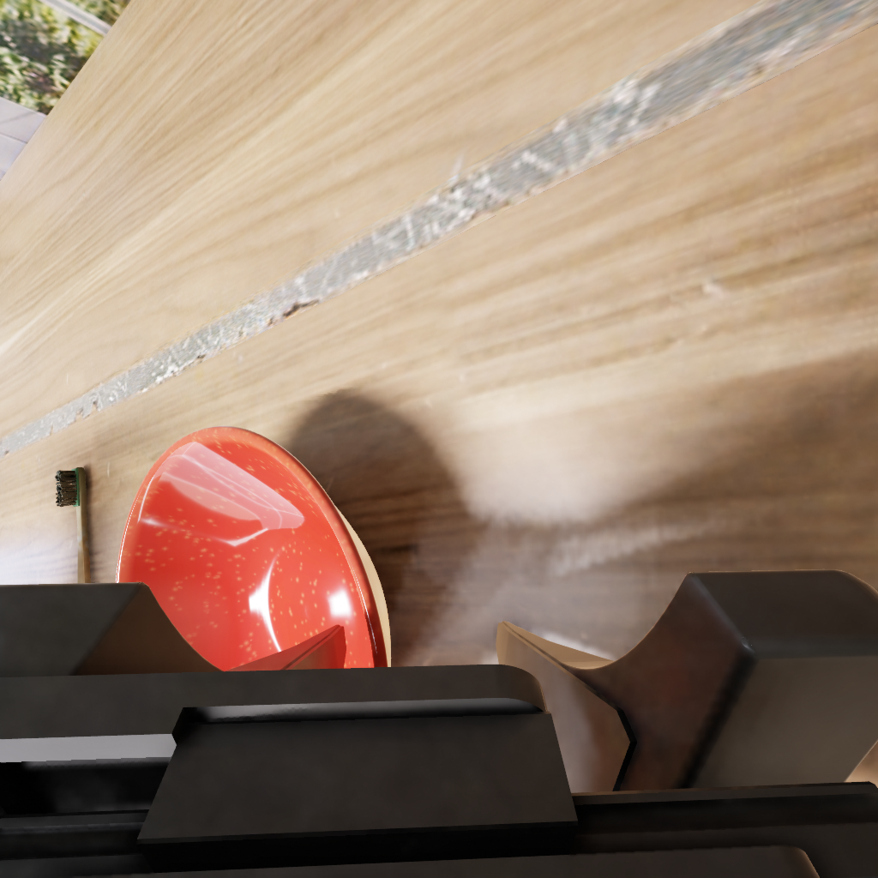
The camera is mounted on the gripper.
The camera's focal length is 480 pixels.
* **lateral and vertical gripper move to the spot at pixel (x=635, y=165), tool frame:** Right 0.070 metres / up 0.134 metres.
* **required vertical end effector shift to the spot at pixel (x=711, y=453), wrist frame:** Up 0.061 metres.
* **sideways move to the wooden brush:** Left 0.263 metres.
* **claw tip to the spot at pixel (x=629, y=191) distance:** 0.157 metres.
